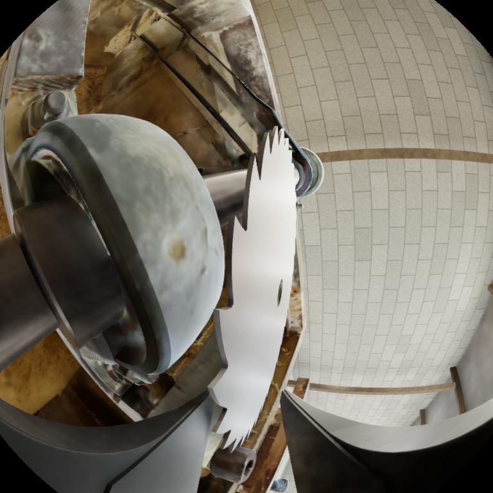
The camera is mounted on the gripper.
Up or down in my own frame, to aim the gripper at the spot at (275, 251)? In the gripper's own frame, pointing straight at the spot at (275, 251) requires the gripper to move up.
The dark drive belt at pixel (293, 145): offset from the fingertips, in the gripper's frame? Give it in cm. It's 7.3 centimeters right, 16.4 centimeters up and 26.8 centimeters forward in the gripper's frame.
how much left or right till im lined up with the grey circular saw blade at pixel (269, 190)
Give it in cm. Looks like 1.3 centimeters right.
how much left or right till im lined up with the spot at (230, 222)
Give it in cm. Looks like 0.6 centimeters left.
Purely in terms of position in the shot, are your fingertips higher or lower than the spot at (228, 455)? In the shot, the fingertips appear higher than the spot at (228, 455).
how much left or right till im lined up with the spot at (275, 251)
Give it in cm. Looks like 2.1 centimeters right.
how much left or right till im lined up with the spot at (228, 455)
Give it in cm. Looks like 1.8 centimeters left.
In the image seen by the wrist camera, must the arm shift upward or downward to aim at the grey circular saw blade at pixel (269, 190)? It's up.
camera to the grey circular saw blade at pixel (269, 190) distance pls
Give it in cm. 12.1 centimeters or so.
